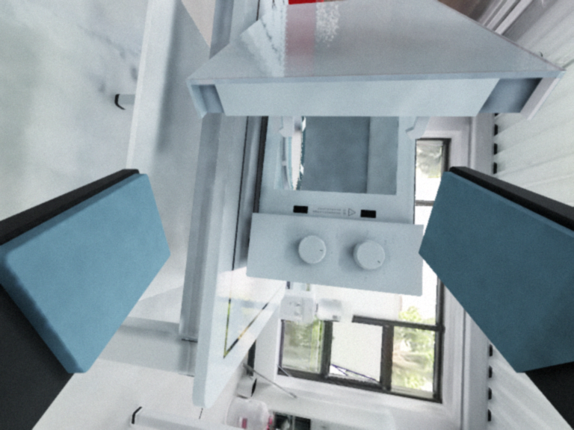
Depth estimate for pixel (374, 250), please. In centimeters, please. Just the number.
30.4

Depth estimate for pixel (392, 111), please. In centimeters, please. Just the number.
17.0

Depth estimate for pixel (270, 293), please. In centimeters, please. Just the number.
62.1

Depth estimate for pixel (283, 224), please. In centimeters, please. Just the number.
34.5

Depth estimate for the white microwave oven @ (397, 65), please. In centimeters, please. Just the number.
16.0

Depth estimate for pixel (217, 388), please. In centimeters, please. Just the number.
31.5

